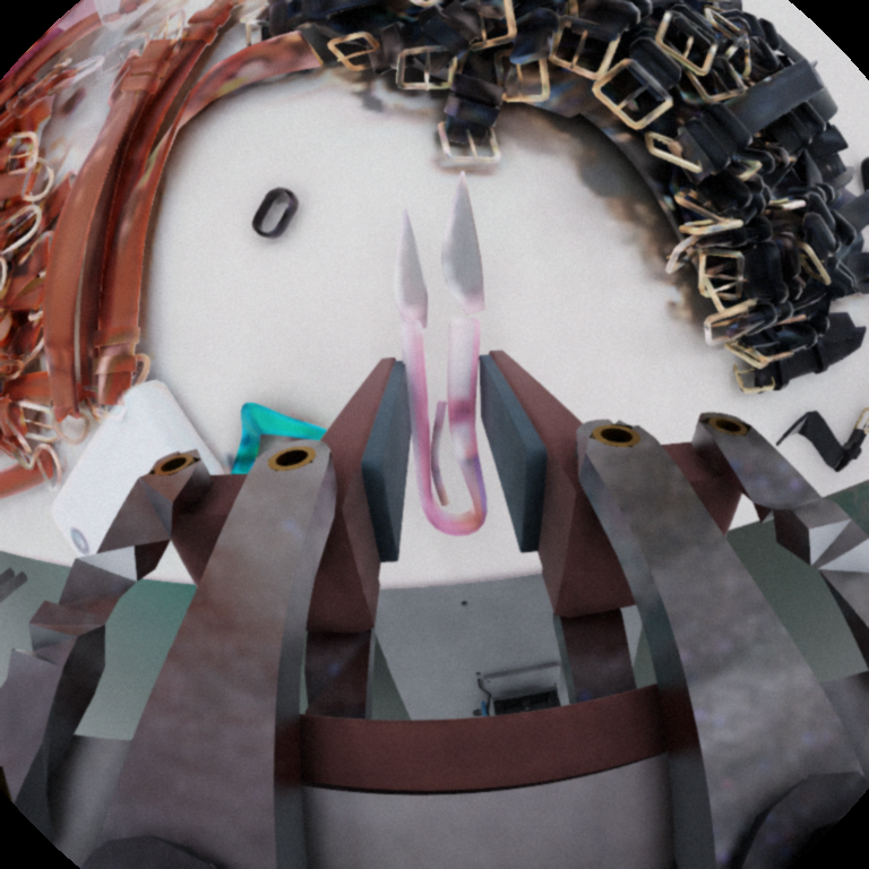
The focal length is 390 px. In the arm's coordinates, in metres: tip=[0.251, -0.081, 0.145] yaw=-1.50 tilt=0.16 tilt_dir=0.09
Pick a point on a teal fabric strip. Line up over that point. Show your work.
Teal fabric strip: pixel (273, 423)
Where the gripper would land: (441, 367)
Offset right in the image ≈ -0.074 m
Offset up in the image ≈ -0.015 m
Image right, in the arm's axes = (cos(yaw), sin(yaw)) = (cos(-1.50), sin(-1.50)) = (0.071, -0.997)
Image up, in the arm's axes = (-sin(yaw), cos(yaw)) = (0.997, 0.071)
Move = offset right * image right + offset up * image up = -0.074 * (0.071, -0.997) + (-0.015) * (0.997, 0.071) = (-0.020, 0.073) m
New position = tip + move = (0.251, -0.081) + (-0.020, 0.073) = (0.231, -0.008) m
Length of the move = sqrt((-0.020)^2 + 0.073^2) = 0.076 m
Lined up already (within 0.02 m)? 0.076 >= 0.02, so no
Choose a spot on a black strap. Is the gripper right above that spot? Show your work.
Black strap: pixel (814, 225)
Where the gripper would land: (441, 367)
Offset right in the image ≈ 0.176 m
Offset up in the image ≈ 0.071 m
Image right, in the arm's axes = (cos(yaw), sin(yaw)) = (cos(-1.50), sin(-1.50)) = (0.071, -0.997)
Image up, in the arm's axes = (-sin(yaw), cos(yaw)) = (0.997, 0.071)
Move = offset right * image right + offset up * image up = 0.176 * (0.071, -0.997) + 0.071 * (0.997, 0.071) = (0.083, -0.170) m
New position = tip + move = (0.251, -0.081) + (0.083, -0.170) = (0.334, -0.251) m
Length of the move = sqrt(0.083^2 + (-0.170)^2) = 0.189 m
Lined up (within 0.02 m)? 0.189 >= 0.02, so no
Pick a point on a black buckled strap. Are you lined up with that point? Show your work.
Black buckled strap: pixel (831, 351)
Where the gripper would land: (441, 367)
Offset right in the image ≈ 0.262 m
Offset up in the image ≈ 0.009 m
Image right, in the arm's axes = (cos(yaw), sin(yaw)) = (cos(-1.50), sin(-1.50)) = (0.071, -0.997)
Image up, in the arm's axes = (-sin(yaw), cos(yaw)) = (0.997, 0.071)
Move = offset right * image right + offset up * image up = 0.262 * (0.071, -0.997) + 0.009 * (0.997, 0.071) = (0.028, -0.261) m
New position = tip + move = (0.251, -0.081) + (0.028, -0.261) = (0.279, -0.342) m
Length of the move = sqrt(0.028^2 + (-0.261)^2) = 0.262 m
Lined up (within 0.02 m)? 0.262 >= 0.02, so no
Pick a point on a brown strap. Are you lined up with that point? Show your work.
Brown strap: pixel (80, 221)
Where the gripper would land: (441, 367)
Offset right in the image ≈ -0.171 m
Offset up in the image ≈ 0.102 m
Image right, in the arm's axes = (cos(yaw), sin(yaw)) = (cos(-1.50), sin(-1.50)) = (0.071, -0.997)
Image up, in the arm's axes = (-sin(yaw), cos(yaw)) = (0.997, 0.071)
Move = offset right * image right + offset up * image up = -0.171 * (0.071, -0.997) + 0.102 * (0.997, 0.071) = (0.090, 0.178) m
New position = tip + move = (0.251, -0.081) + (0.090, 0.178) = (0.341, 0.097) m
Length of the move = sqrt(0.090^2 + 0.178^2) = 0.199 m
Lined up (within 0.02 m)? 0.199 >= 0.02, so no
